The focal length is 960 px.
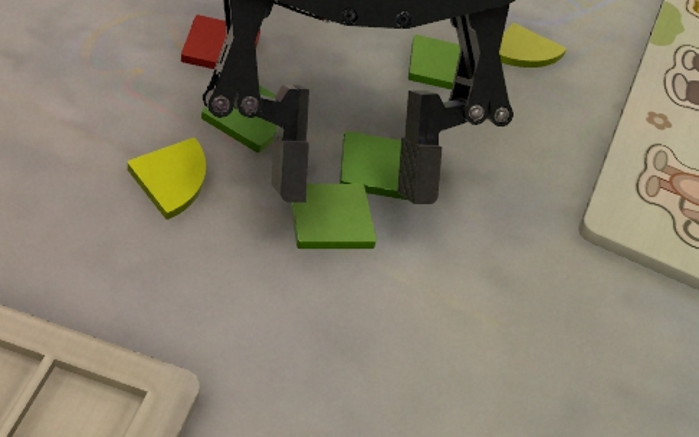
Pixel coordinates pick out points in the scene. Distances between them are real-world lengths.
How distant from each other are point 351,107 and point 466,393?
12.5 centimetres

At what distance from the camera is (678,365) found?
0.992 feet

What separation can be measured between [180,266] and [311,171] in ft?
0.20

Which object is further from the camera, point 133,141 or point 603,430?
point 133,141

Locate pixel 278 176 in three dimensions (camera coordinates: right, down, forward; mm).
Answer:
(-21, -13, 288)

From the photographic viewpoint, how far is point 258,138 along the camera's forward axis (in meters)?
0.33

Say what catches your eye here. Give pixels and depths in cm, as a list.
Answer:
- animal peg puzzle board [603, 226]: 33.1 cm

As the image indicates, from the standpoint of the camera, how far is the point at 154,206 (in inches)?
12.07

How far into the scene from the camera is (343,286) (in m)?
0.30

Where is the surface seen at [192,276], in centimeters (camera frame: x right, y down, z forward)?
(-4.8, 1.8, 29.0)

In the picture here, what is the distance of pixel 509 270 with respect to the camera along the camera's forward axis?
31.6 cm

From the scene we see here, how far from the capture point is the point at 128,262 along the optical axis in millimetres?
290

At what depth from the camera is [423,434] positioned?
26.8cm

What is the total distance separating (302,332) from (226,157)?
0.07 metres

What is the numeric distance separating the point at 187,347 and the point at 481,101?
0.374 feet

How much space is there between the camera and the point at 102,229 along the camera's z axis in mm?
296

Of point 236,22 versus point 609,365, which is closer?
point 236,22

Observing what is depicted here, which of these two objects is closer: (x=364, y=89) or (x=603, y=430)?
(x=603, y=430)
